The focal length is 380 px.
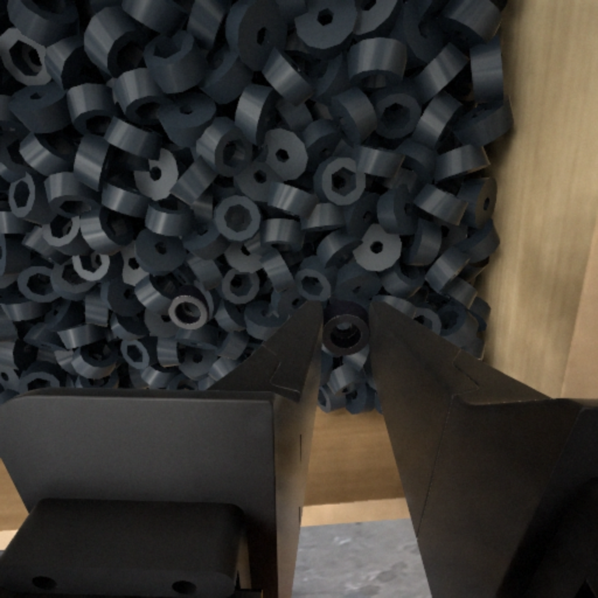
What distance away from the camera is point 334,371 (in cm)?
14.0

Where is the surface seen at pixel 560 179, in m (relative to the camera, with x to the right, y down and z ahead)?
(0.061, -0.028, 0.090)

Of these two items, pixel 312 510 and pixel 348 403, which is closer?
pixel 312 510

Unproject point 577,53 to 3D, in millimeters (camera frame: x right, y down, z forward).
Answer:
(58, -51, 79)

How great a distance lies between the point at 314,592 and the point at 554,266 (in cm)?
32.4

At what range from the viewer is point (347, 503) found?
0.399ft

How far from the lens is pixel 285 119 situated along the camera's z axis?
0.358 feet

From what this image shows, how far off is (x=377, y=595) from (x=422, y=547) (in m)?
0.300

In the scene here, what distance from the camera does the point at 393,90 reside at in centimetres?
10.4

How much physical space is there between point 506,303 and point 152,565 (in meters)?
0.123

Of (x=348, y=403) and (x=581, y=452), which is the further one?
(x=348, y=403)

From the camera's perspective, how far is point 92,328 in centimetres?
13.7

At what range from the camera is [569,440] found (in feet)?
0.122

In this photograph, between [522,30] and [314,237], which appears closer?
[522,30]

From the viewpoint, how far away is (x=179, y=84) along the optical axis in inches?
3.84

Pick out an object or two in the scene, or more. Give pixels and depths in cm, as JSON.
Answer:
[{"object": "small black cylinder", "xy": [341, 338], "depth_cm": 11.4}]

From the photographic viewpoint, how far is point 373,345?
0.102 meters

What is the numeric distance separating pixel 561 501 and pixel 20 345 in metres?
0.167
